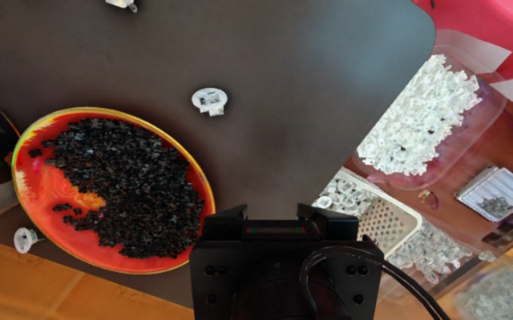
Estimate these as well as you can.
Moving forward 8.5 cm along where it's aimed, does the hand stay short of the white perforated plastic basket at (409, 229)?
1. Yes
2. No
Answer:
1
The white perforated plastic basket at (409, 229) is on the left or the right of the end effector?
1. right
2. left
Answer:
1
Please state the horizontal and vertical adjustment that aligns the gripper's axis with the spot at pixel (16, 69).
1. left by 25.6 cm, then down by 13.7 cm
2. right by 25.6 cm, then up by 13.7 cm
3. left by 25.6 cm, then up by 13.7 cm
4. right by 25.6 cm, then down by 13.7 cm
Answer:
3
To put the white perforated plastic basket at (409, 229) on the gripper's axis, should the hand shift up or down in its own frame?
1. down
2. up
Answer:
1
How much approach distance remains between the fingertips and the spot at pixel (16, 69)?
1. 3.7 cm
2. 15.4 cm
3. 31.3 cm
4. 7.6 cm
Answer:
1
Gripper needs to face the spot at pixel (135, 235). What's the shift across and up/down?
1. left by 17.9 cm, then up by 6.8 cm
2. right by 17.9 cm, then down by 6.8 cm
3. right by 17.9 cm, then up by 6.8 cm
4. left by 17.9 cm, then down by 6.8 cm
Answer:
4
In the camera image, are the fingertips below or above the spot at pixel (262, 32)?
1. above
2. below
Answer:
2
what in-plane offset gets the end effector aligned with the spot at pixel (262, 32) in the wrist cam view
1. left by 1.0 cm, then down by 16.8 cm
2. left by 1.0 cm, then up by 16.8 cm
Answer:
2
